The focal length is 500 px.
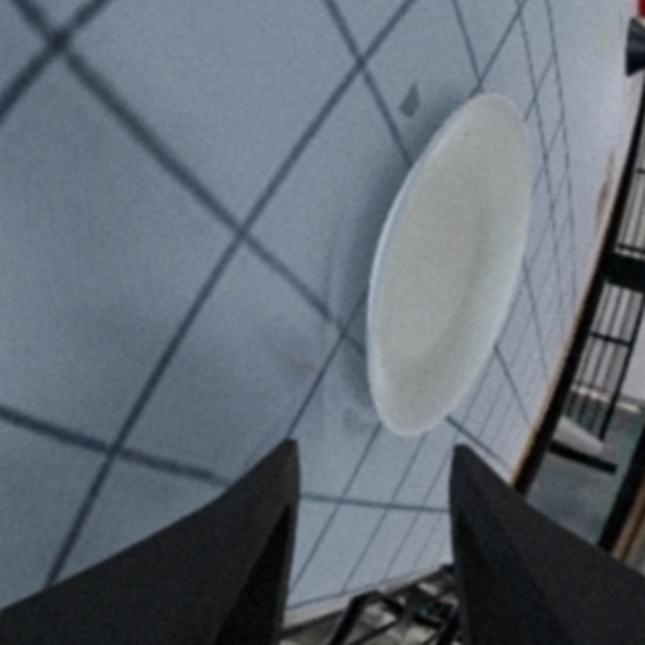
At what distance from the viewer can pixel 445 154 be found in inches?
7.53

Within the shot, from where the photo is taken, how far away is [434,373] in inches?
9.65

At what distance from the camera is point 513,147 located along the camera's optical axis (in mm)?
219

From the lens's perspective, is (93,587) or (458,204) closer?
(93,587)

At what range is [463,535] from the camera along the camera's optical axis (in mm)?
93

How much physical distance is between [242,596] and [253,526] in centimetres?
2.8

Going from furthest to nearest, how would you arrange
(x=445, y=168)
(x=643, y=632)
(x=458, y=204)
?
(x=458, y=204), (x=445, y=168), (x=643, y=632)

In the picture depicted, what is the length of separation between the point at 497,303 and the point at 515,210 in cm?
5.4

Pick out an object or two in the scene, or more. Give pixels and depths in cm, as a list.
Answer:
- white plate (429,348): 24.4 cm

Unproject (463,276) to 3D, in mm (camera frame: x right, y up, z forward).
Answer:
(74, 24, 253)

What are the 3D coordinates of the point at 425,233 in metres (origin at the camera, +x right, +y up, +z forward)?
(0.043, 0.037, 0.203)

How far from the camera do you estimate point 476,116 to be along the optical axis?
17.8 cm

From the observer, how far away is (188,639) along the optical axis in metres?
0.05

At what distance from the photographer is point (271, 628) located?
0.08m

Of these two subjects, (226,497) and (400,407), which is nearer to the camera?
(226,497)

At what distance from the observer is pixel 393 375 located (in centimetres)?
21.2

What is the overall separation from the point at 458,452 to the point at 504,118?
0.531 ft

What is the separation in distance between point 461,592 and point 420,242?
0.476 feet
